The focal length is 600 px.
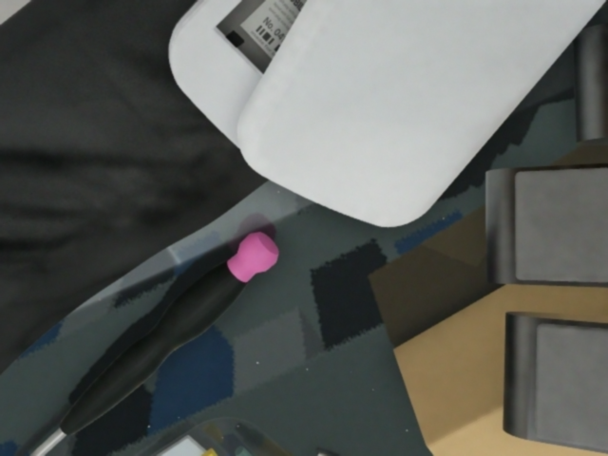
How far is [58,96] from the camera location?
157 millimetres

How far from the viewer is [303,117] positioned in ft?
0.497

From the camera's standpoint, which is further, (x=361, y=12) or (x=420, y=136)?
(x=420, y=136)

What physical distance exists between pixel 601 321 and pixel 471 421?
54 millimetres

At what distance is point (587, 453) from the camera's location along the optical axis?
18.5 cm

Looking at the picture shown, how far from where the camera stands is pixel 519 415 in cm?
14.2

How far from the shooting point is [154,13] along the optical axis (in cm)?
15.0

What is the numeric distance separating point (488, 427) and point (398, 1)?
0.120 meters

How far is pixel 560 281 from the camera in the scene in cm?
14.2

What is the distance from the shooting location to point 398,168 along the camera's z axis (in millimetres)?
166

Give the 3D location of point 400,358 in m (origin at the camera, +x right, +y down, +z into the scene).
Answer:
(0.034, 0.045, 0.209)

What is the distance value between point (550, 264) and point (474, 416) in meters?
0.058

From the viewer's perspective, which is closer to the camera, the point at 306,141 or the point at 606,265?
the point at 606,265

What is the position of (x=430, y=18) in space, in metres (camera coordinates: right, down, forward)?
(0.030, -0.049, 0.141)

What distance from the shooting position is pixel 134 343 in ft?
0.647

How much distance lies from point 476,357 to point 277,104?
103 millimetres
